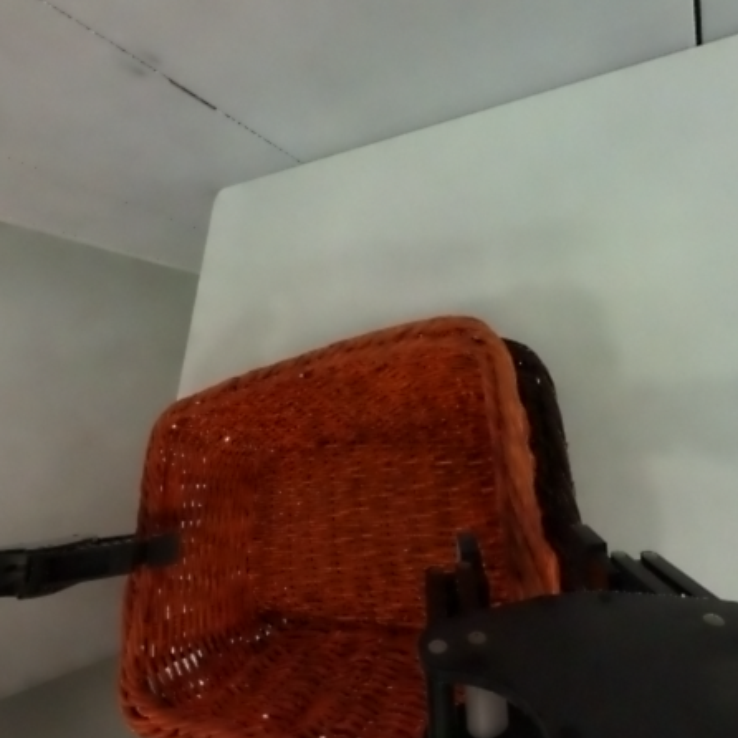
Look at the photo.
What is the distance between the camera and the spot at pixel (119,45)? Write numbers in words. Answer: three hundred sixty millimetres
Estimate how far from the lens the orange basket seen at (416,374) is. Write numbers in words. Answer: two hundred sixty millimetres
Distance from camera to the spot at pixel (240,470) minus distance to the spot at pixel (412,518): what is it? Write numbers in words. Answer: ninety-six millimetres
What's the length of the vector from the spot at pixel (240,470) to the orange basket seen at (416,374)? Write numbers in words. Answer: two hundred three millimetres
How much extra depth does the spot at pixel (275,209) have over the spot at pixel (579,315)? Write numbers in words. Answer: two hundred forty-four millimetres
How far away does the spot at pixel (632,172) sit from the point where this was shot? Write numbers in words. Answer: two hundred seventy-one millimetres
